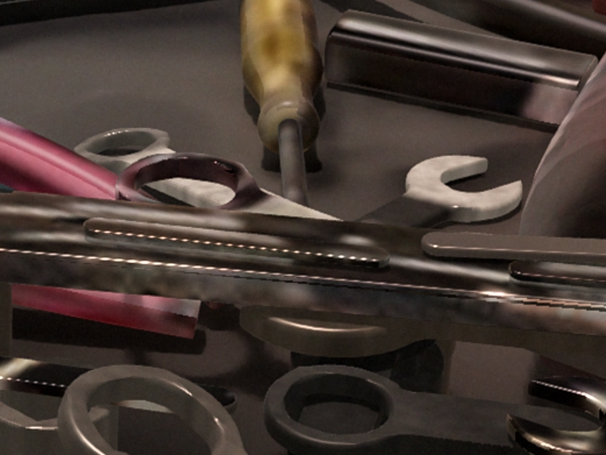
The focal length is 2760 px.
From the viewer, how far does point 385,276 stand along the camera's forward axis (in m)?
0.551

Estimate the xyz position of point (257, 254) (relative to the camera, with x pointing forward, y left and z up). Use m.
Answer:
(0.553, 0.009, -0.005)

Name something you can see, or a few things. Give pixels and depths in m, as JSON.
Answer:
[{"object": "yellow handled screwdriver", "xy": [296, 52], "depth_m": 0.738}, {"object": "metal bar", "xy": [368, 62], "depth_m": 0.758}]

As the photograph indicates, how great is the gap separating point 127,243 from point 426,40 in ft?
0.725

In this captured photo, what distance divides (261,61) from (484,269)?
19.5cm

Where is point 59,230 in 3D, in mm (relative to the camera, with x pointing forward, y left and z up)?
(559, 49, -1)

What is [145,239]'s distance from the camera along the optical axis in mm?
554

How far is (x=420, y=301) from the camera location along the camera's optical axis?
1.802ft

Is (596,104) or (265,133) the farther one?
(265,133)

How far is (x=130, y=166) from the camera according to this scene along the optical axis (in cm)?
62.9

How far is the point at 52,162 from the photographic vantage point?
661mm

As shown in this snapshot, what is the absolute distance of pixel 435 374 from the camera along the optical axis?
0.564 meters

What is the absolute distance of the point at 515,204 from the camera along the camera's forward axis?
706 millimetres

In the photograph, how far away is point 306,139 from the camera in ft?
2.352

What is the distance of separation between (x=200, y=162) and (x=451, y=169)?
0.103m

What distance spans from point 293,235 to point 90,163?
0.365 feet

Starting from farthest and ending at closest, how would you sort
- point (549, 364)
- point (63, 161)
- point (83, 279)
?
point (63, 161), point (549, 364), point (83, 279)

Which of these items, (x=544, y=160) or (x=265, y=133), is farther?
(x=265, y=133)
